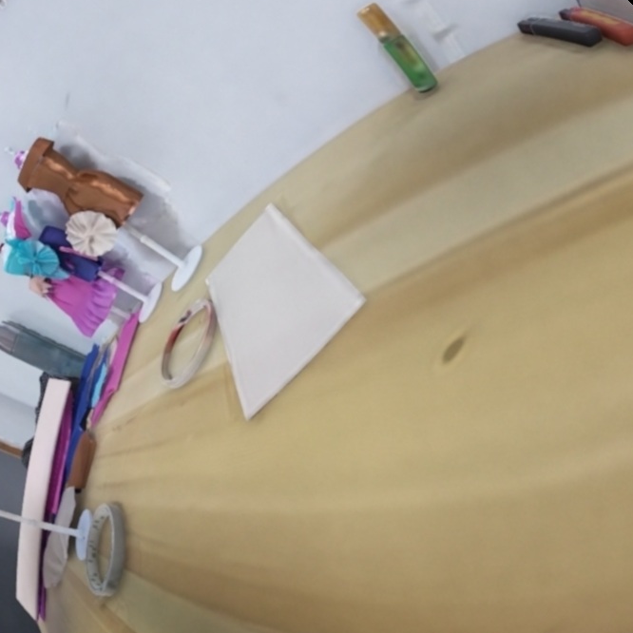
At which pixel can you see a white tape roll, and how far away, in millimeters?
[111,579], 181 millimeters

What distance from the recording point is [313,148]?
12.27 inches

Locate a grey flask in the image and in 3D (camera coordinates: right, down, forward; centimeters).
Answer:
(66, 365), at (-52.7, 9.0, 58.5)

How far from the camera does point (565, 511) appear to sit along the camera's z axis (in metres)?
0.069

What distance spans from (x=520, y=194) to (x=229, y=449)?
199 mm

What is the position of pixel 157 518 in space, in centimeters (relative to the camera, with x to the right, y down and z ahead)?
(-11.1, 14.1, 19.3)

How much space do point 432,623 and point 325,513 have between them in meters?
0.062

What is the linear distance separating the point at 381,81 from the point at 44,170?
32.9 centimetres

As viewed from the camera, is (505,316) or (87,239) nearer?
(505,316)

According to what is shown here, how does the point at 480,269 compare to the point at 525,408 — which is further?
the point at 480,269

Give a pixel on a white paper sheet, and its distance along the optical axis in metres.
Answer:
[267,316], 0.215 metres

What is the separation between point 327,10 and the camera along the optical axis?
0.202 meters

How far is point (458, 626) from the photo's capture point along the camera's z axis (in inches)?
2.63

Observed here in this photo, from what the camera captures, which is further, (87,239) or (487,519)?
(87,239)

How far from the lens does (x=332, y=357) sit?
162mm

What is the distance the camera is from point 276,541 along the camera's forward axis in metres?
0.127

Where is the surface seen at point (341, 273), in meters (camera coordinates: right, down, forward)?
(0.014, -0.024, 0.187)

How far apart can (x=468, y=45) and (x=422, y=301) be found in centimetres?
25.6

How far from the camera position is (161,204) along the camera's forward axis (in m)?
0.357

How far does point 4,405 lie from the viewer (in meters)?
0.920
